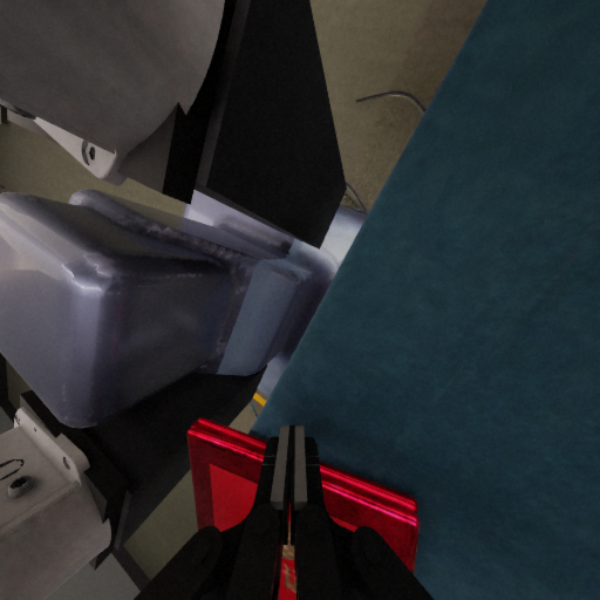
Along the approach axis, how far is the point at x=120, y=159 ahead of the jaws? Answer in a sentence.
I'd say 4.2 cm.
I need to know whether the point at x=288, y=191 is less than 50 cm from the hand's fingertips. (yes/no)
yes
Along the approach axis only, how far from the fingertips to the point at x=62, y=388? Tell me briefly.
6.7 cm from the fingertips.
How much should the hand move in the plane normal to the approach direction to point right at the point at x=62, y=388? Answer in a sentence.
Move 21.9 cm to the left and 1.0 cm down.
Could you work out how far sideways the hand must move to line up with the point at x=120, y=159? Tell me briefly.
Should be 11.1 cm to the left.
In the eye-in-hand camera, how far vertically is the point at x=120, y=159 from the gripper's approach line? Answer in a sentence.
Moving 17.0 cm up aligns it.
